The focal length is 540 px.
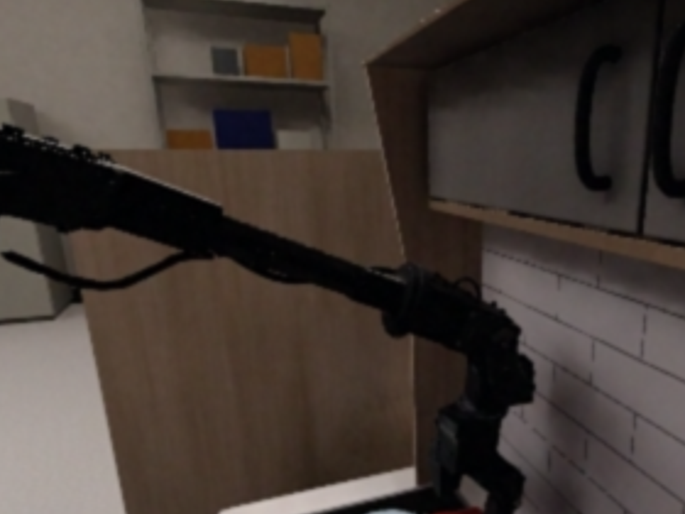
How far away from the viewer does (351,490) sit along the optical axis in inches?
22.58

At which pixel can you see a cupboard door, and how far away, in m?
(551, 150), 0.300 m

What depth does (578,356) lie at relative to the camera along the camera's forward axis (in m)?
0.371

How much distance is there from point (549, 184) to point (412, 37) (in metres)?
0.140

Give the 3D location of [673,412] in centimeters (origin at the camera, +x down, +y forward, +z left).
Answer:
(9.1, 27.5, -19.8)

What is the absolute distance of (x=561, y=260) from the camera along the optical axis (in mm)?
389

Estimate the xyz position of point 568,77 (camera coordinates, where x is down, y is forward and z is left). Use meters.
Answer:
(-0.096, 0.281, -0.125)

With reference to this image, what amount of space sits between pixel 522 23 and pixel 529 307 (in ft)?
0.741

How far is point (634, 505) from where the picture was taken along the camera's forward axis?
12.26 inches

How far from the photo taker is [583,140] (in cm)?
24.1

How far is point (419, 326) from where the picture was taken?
0.353m

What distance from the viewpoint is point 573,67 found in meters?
0.276

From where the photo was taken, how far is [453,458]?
381mm
